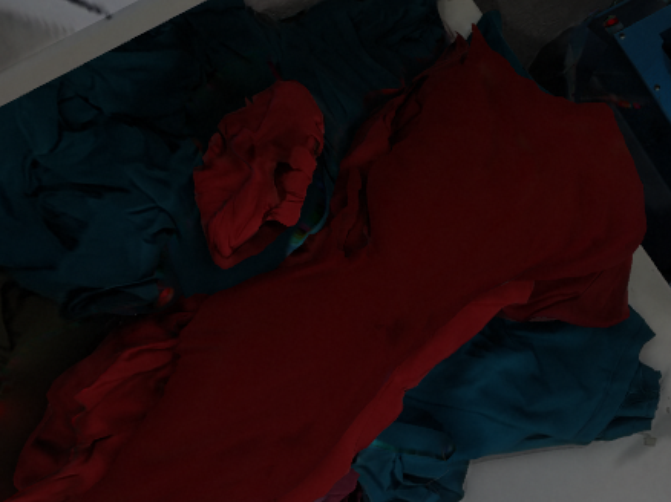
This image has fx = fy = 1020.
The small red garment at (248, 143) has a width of 3.7 in.
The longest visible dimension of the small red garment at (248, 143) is 6.5 in.
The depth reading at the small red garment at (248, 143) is 33.1 in.
